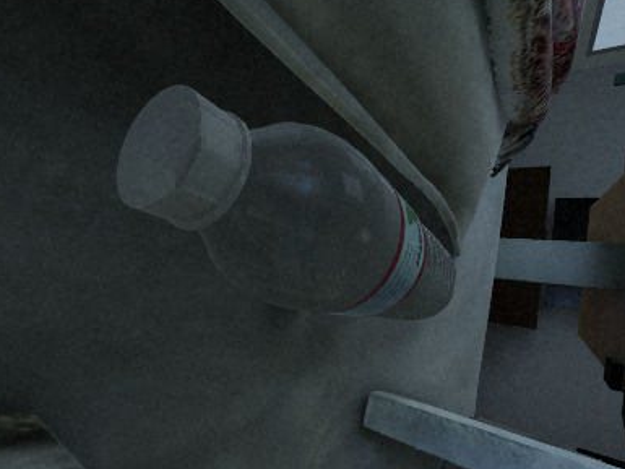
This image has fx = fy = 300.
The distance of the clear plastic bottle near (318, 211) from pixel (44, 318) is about 77 mm.
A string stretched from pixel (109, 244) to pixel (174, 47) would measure 91 mm.
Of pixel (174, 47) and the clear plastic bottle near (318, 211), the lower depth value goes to the clear plastic bottle near (318, 211).
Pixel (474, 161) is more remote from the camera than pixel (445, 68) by 54 mm.
